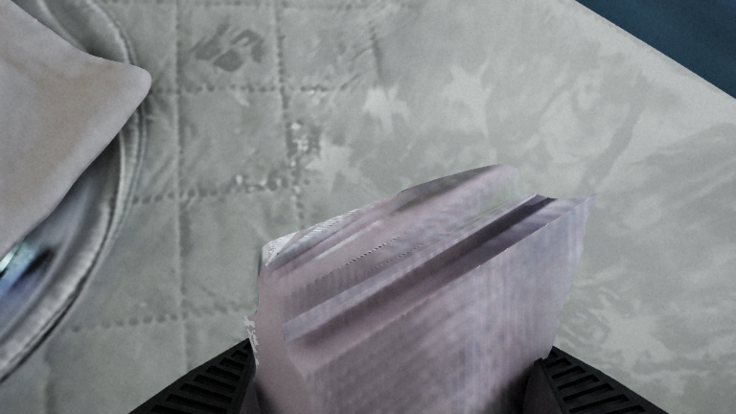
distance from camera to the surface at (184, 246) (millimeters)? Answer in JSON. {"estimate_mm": 297}
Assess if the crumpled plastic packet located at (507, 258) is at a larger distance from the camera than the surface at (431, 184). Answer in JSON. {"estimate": true}
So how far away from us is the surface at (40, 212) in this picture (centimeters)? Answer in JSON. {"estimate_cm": 28.5}
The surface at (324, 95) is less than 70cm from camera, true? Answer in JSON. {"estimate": true}
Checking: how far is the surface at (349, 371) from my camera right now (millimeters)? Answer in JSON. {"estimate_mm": 142}
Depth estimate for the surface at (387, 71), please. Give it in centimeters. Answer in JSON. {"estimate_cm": 36.6}
